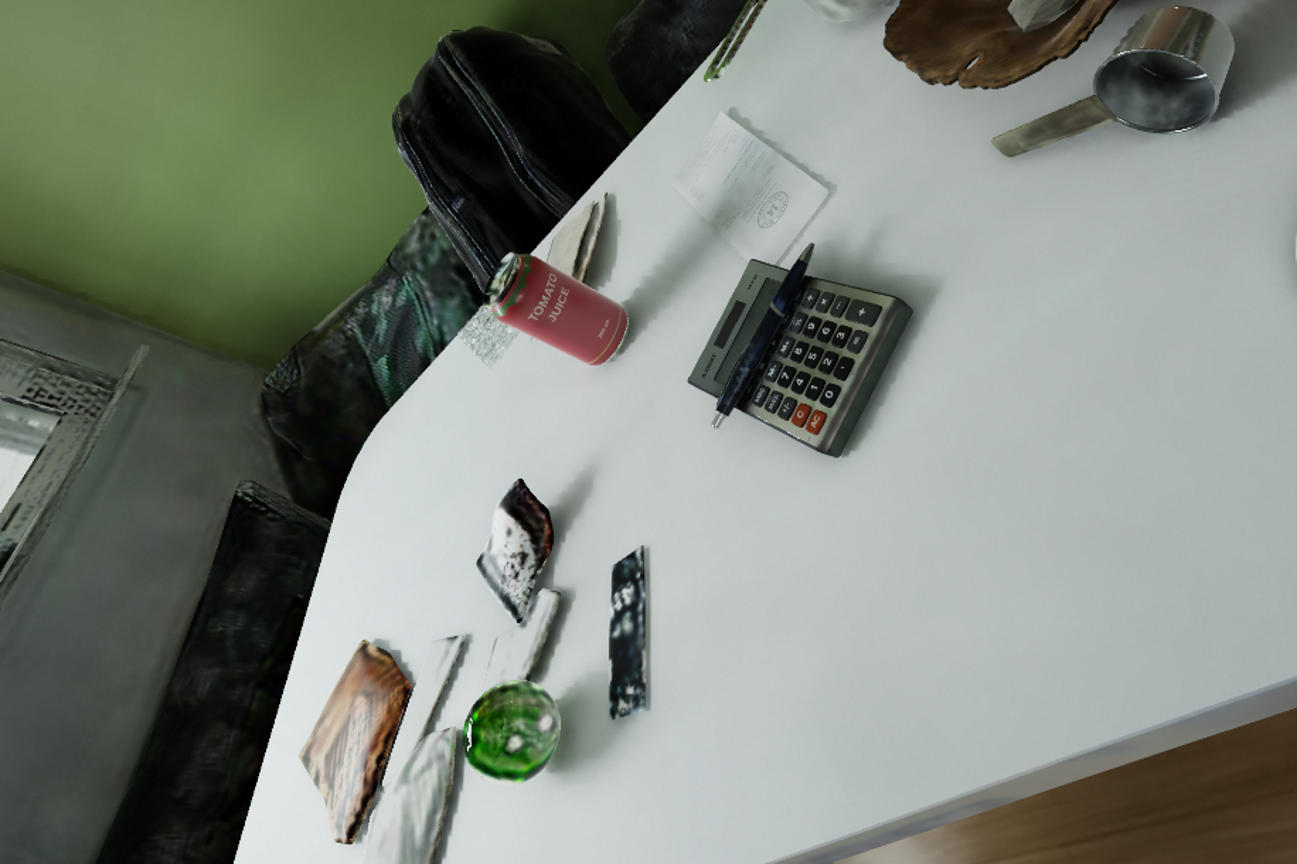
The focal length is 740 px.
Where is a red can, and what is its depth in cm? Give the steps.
Pixel: (596, 333)
Edges: (491, 275), (622, 341)
Apparent size = √((622 - 491)² + (341 - 275)²) = 147 px
Actual size ≈ 13.3 cm
Depth = focal length × actual size / apparent size = 740 × 13.3 / 147 = 67.0 cm
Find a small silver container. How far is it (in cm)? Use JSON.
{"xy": [1185, 65], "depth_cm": 36.0}
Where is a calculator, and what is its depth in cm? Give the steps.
Pixel: (817, 367)
Edges: (785, 434), (862, 288)
Apparent size = √((862 - 785)² + (434 - 288)²) = 165 px
Actual size ≈ 10.1 cm
Depth = focal length × actual size / apparent size = 740 × 10.1 / 165 = 45.3 cm
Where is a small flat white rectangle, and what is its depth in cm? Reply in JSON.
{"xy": [510, 659], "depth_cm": 59.2}
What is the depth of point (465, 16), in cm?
136.2
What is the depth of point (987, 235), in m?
0.421
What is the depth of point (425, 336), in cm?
165.2
